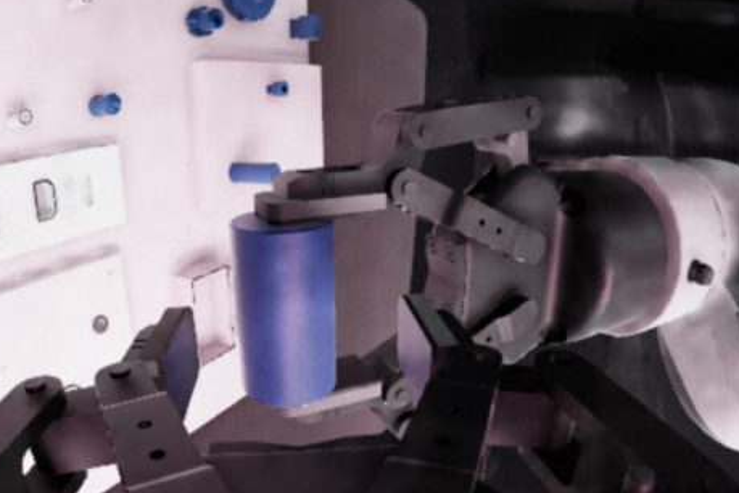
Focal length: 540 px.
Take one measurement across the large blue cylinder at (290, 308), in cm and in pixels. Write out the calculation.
True span ≈ 3.1 cm
Endpoints: (235, 309), (334, 308)
Span in the image = sqrt((334 - 235)^2 + (309 - 308)^2) = 99 px
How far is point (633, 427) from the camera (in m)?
0.080
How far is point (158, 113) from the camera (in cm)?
32.3
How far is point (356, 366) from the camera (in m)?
0.196
